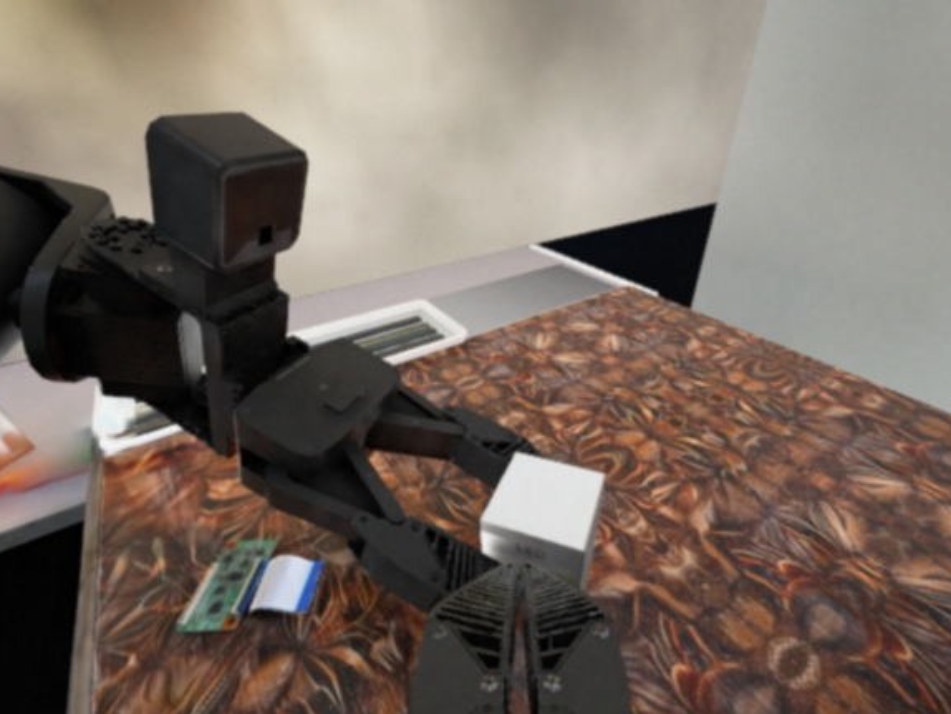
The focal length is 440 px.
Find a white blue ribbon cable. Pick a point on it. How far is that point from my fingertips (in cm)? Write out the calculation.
Where the fingertips would meet: at (518, 571), depth ~ 18.8 cm
White blue ribbon cable: at (289, 578), depth ~ 26.4 cm
Forward = object depth - fingertip depth = 26.4 - 18.8 = 7.6 cm
Right of the fingertips ~ -13.7 cm
Down from the fingertips ~ 3.5 cm
Distance = sqrt(forward**2 + right**2 + down**2) = sqrt(7.6**2 + (-13.7)**2 + 3.5**2) = 16.1 cm
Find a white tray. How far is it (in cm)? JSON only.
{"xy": [405, 310], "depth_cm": 58.2}
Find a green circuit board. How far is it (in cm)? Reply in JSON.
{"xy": [229, 588], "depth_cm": 26.5}
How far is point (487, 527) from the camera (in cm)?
20.2
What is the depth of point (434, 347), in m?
0.496
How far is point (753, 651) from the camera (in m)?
0.239
